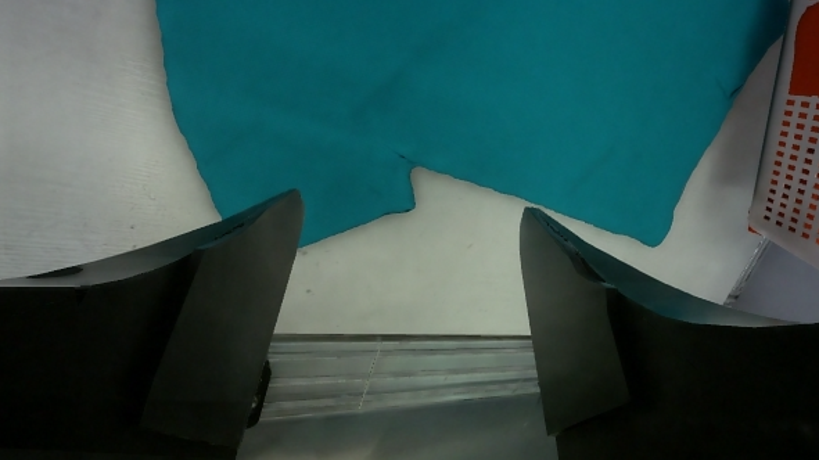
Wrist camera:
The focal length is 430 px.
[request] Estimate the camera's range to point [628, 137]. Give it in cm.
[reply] Approximately 46.7cm.
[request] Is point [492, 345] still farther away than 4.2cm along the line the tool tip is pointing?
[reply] Yes.
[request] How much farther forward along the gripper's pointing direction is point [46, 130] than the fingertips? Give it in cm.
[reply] Approximately 9.9cm.
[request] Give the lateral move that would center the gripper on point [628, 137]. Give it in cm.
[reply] Right by 20.2cm.
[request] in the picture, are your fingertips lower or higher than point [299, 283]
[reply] Higher.
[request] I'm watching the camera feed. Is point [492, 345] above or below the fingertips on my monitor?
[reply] Below.
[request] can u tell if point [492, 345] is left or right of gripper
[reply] Right.
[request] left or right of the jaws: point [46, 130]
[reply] Left.
